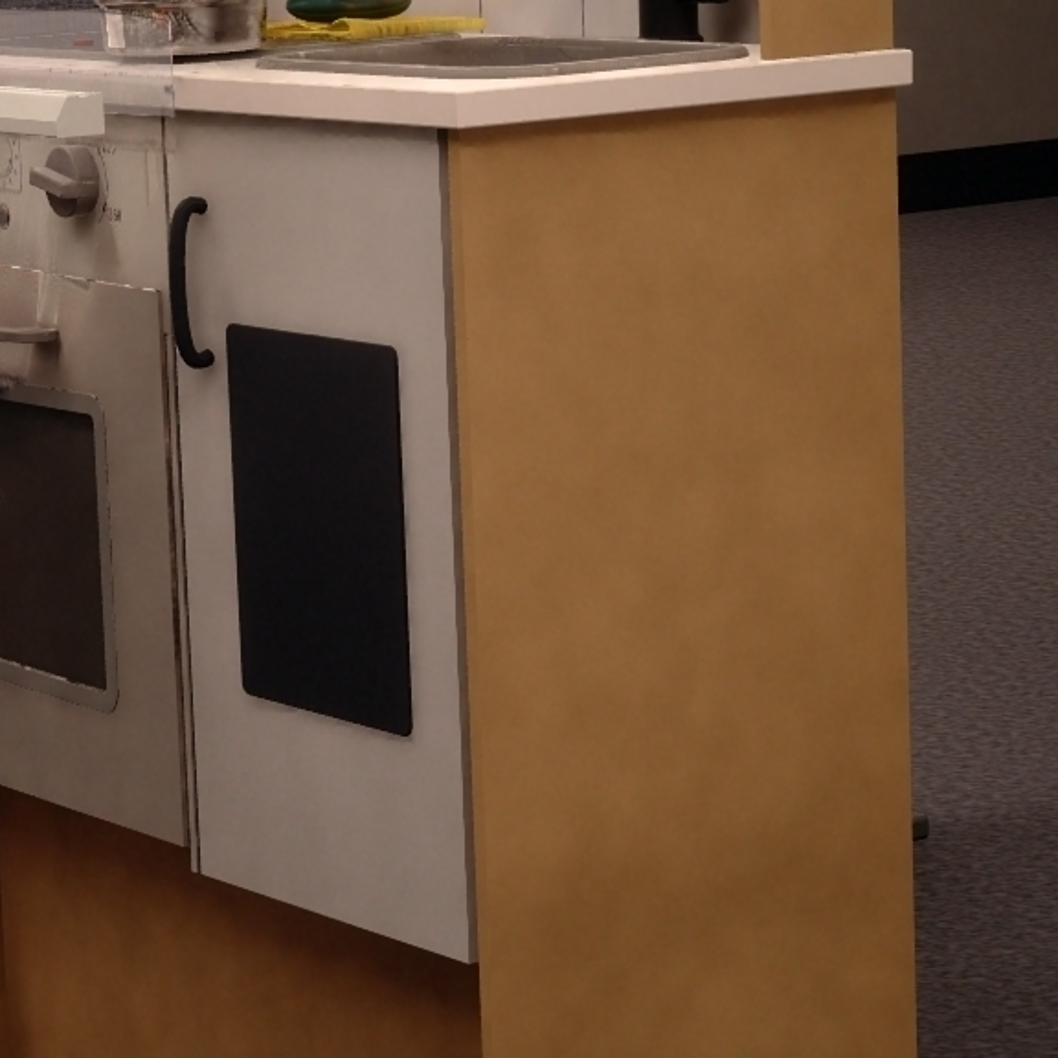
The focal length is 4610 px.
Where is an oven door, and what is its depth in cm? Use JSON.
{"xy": [2, 496], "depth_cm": 267.4}
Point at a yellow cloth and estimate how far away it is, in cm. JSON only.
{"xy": [447, 22], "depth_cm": 262.5}
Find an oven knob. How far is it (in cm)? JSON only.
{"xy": [78, 180], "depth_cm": 252.7}
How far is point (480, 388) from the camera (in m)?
2.259
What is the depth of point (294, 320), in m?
2.383
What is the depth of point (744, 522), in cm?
235.5
